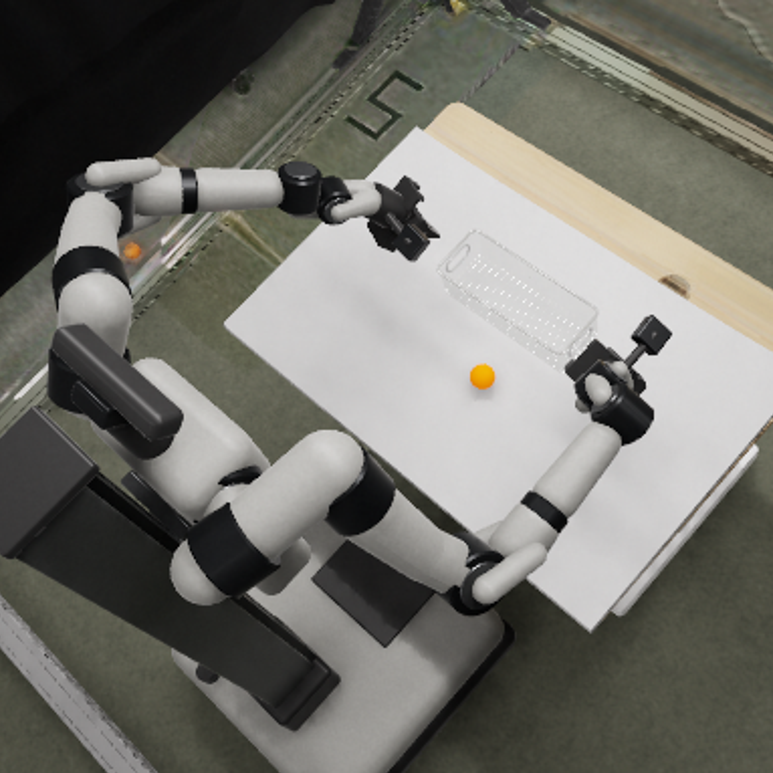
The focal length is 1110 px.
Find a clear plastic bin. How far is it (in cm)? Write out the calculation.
Location: (501, 279)
Opposite edges: (498, 328), (538, 270)
Size in pixels = sqrt((538 - 498)^2 + (328 - 270)^2) = 70 px
Actual size: about 11.1 cm
Distance from the camera = focal length * actual size / size in pixels = 1110 * 11.1 / 70 = 176.0 cm
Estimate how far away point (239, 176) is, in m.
1.57
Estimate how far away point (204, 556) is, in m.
1.21
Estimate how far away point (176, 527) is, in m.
1.33
